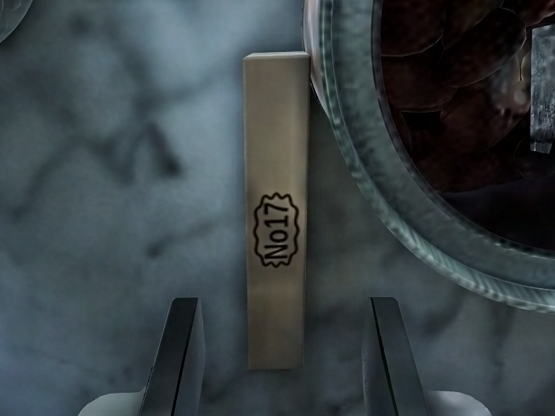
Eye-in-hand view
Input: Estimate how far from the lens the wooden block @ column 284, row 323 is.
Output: 122 millimeters
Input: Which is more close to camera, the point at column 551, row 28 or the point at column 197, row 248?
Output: The point at column 551, row 28
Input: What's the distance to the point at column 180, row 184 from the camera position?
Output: 137 millimeters
